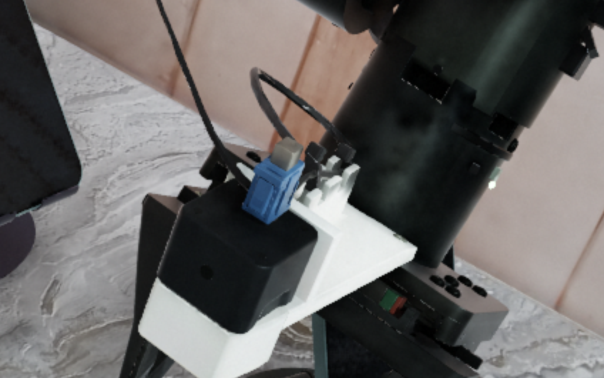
Q1. Camera-wise, the surface at 111,270 or the surface at 564,211, which is closer?
A1. The surface at 111,270

Q2. Compute the depth of the surface at 423,355 in camera coordinates. Use m.
A2. 0.46 metres

Q3. is the surface at 214,343 nearer to camera compared to the surface at 426,139
A3. Yes

Q4. Work out how far the surface at 507,36 is from the camera's viewpoint. Use m.
A4. 0.47 metres

Q5. I need to know: is the surface at 369,129 over 0.24 metres from the camera?
A5. Yes

Q6. For the log: distance between the surface at 507,36 and the surface at 214,343, in m?
A6. 0.14 metres

